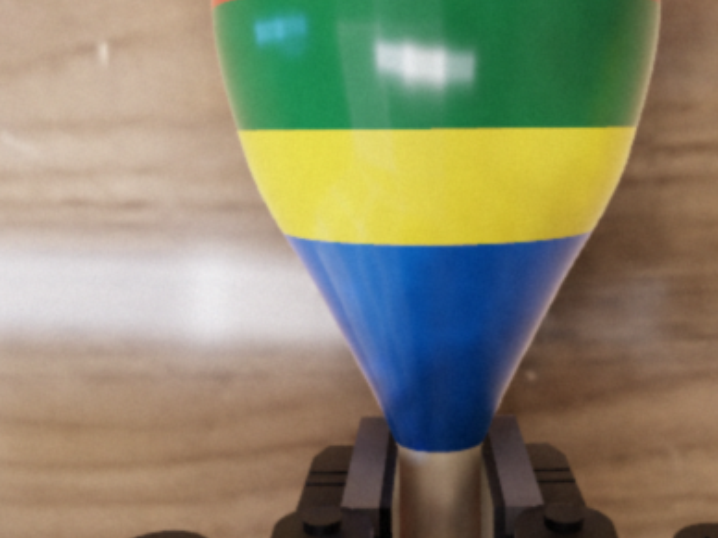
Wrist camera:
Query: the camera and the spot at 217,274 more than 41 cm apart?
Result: No.
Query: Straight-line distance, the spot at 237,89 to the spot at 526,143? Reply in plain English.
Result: Looks like 3.8 cm.
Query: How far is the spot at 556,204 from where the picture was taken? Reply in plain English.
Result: I'd say 11.8 cm.
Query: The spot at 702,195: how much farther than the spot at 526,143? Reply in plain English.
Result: Estimated 5.7 cm.
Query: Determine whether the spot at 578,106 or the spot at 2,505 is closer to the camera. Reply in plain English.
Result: The spot at 578,106 is nearer.
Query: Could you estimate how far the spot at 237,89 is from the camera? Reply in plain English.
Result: Somewhere near 12.4 cm.
